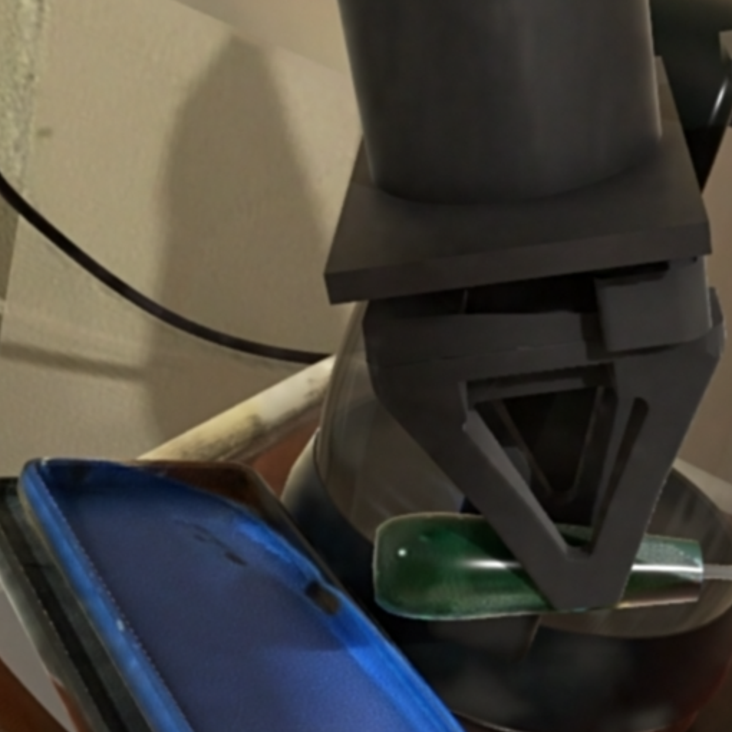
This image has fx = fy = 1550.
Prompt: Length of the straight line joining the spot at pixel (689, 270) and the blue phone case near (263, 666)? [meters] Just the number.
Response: 0.196

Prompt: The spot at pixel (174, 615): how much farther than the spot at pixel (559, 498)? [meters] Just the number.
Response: 0.078

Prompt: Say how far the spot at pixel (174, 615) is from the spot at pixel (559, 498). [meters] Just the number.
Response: 0.130

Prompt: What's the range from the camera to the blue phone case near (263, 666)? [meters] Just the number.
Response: 0.418

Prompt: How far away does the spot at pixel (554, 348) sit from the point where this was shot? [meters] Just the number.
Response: 0.287

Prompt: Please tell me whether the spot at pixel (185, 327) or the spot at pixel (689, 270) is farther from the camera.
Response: spot at pixel (185, 327)

